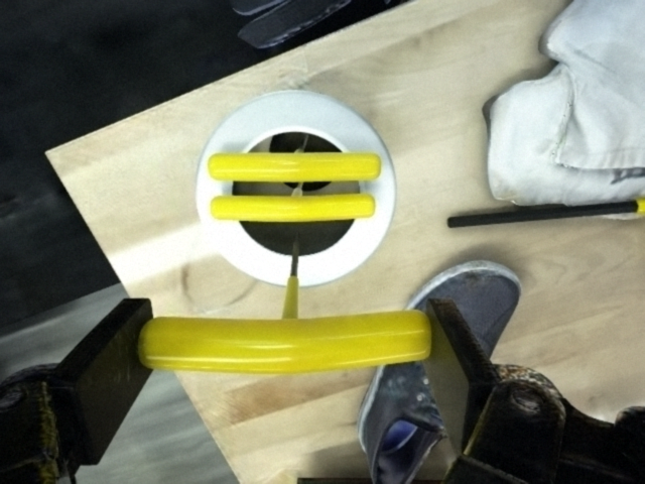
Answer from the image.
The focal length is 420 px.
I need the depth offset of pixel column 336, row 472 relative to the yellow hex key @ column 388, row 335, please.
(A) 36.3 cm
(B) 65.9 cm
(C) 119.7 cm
A
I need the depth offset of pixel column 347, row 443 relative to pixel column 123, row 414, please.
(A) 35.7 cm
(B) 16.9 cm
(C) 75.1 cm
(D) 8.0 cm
A
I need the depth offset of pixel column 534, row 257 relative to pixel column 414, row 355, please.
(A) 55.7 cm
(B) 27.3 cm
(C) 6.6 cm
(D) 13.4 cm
B
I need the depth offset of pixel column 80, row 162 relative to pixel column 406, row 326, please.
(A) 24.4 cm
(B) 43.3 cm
A
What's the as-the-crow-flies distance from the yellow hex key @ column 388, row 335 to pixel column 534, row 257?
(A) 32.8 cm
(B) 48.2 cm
A
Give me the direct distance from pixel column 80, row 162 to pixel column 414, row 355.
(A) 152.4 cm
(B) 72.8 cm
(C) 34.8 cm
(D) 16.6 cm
C
